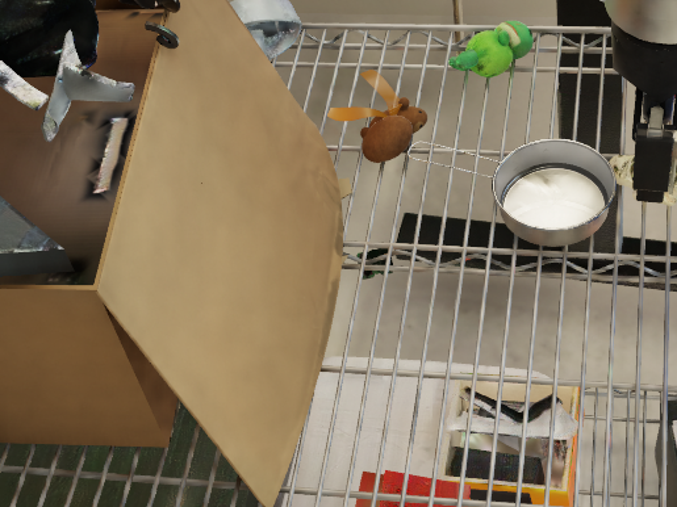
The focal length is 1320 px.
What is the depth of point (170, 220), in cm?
89.4
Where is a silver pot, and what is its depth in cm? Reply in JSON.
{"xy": [547, 192], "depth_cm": 108.6}
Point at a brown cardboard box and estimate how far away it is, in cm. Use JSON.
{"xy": [201, 153], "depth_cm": 95.7}
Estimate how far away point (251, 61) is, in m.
1.06
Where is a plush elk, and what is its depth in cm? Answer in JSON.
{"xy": [385, 135], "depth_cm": 111.0}
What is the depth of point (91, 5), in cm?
96.5
